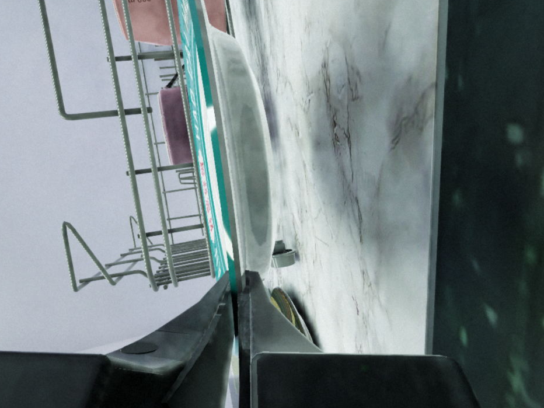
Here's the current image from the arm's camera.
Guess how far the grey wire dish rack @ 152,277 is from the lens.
0.335 m.

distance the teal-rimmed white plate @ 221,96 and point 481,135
0.090 m.

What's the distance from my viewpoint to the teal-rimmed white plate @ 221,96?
0.108 m.

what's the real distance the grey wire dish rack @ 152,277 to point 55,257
0.655 m.

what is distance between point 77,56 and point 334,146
0.742 m.

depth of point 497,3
0.111 m.

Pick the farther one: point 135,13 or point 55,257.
Point 55,257.

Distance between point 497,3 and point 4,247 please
1.000 m.

